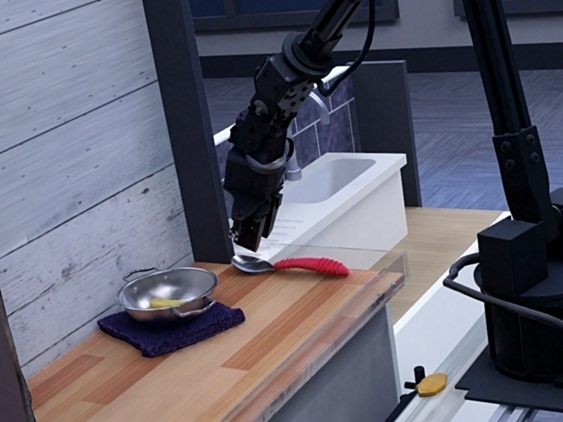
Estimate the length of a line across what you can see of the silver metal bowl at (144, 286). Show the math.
Real span ≈ 9.4 cm
Edge pixels: (115, 295), (211, 297)
Span in pixels = sqrt((211 - 115)^2 + (297 - 295)^2) = 96 px
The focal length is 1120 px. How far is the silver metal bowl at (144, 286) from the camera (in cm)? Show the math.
Depth = focal length * real span / span in pixels = 1120 * 9.4 / 96 = 109.7 cm
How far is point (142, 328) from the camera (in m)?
1.073
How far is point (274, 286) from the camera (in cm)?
114.1
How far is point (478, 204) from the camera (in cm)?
299.6
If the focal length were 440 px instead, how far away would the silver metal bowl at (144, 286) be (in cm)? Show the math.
Depth = focal length * real span / span in pixels = 440 * 9.4 / 96 = 43.1 cm
